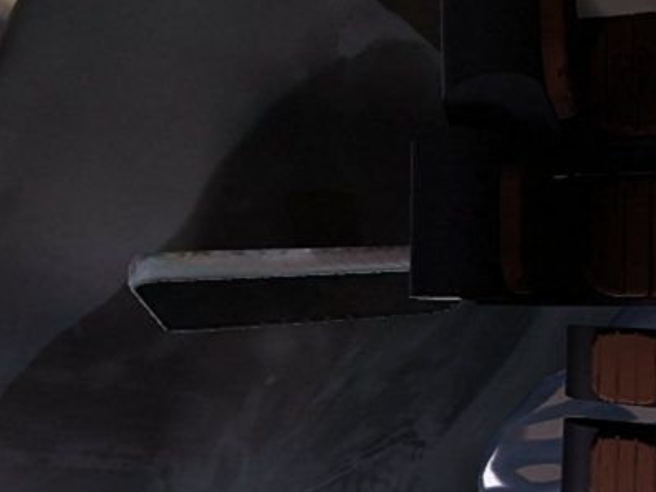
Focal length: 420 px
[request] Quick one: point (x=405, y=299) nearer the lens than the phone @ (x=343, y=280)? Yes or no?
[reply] No
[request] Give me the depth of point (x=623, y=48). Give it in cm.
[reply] 5.9 centimetres
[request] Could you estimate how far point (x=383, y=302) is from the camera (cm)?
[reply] 20.0 centimetres
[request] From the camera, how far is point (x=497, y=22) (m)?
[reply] 0.044 metres
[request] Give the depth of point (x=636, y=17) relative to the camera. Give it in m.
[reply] 0.059 metres
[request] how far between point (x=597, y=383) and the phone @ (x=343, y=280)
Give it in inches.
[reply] 3.8 inches
